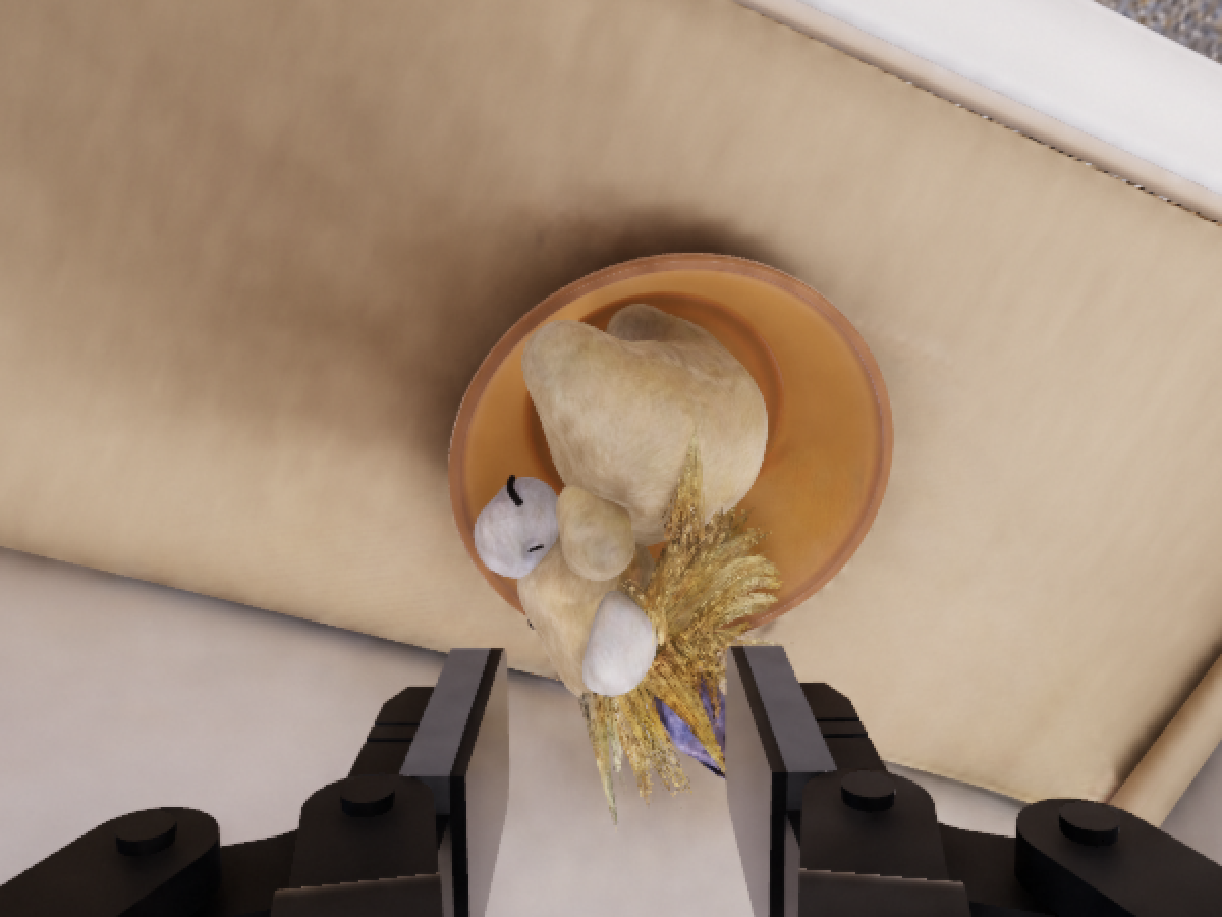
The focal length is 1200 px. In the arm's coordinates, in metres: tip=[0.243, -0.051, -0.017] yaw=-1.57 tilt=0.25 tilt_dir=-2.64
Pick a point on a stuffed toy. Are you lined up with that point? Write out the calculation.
Stuffed toy: at (660, 418)
Spot straight below the gripper: (582, 569)
Offset right in the image ≈ 0.012 m
Offset up in the image ≈ 0.024 m
Image right, in the arm's axes = (cos(yaw), sin(yaw)) = (cos(-1.57), sin(-1.57)) = (0.001, -1.000)
Image up, in the arm's axes = (-sin(yaw), cos(yaw)) = (1.000, 0.001)
Move = offset right · image right + offset up · image up = 0.012 · (0.001, -1.000) + 0.024 · (1.000, 0.001) = (0.024, -0.012) m
New position = tip + move = (0.243, -0.051) + (0.024, -0.012) = (0.267, -0.063) m
Distance to move = √(0.024² + (-0.012)²) = 0.027 m
Lined up (within 0.02 m)? 0.027 ≥ 0.02, so no
